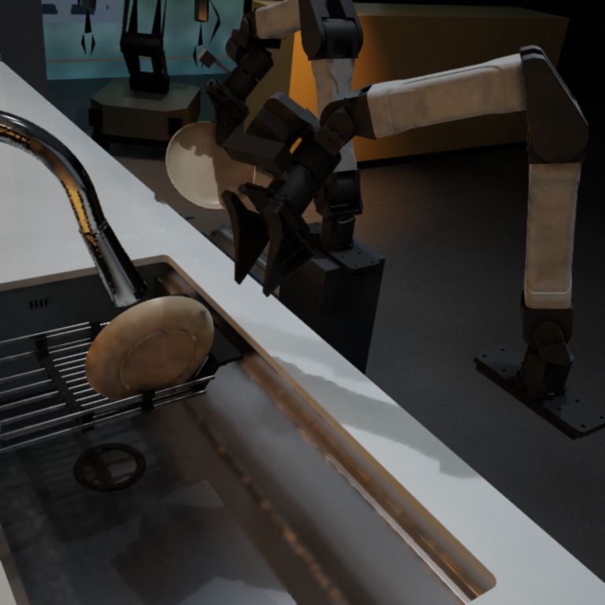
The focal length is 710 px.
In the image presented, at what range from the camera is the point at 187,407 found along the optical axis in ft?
4.151

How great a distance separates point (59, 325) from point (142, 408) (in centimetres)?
30.3

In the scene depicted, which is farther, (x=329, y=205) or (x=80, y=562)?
(x=329, y=205)

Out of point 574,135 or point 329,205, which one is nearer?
point 574,135

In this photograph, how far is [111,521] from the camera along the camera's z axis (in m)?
1.031

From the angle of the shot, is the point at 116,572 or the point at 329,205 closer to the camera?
the point at 116,572

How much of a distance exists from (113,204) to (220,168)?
239 mm

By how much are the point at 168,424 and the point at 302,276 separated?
0.371m

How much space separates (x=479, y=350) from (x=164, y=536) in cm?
190.5

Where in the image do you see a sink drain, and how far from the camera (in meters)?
[113, 473], 1.115 meters

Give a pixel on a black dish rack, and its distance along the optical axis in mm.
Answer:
(224, 354), 1079 mm

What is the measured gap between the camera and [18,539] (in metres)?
0.985

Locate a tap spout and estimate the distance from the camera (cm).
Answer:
(80, 199), 64.8 cm

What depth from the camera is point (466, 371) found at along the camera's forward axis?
257.0 centimetres

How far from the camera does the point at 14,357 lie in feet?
3.587

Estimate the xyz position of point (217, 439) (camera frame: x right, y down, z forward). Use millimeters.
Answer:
(-142, 229, 1193)

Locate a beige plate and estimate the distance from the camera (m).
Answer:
(142,361), 0.982 m

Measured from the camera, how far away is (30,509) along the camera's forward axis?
1.033 meters

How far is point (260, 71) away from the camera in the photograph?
1470 mm

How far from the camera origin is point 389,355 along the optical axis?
102.68 inches

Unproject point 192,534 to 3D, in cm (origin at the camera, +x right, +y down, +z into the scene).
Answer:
(-15.8, 33.3, 102.4)
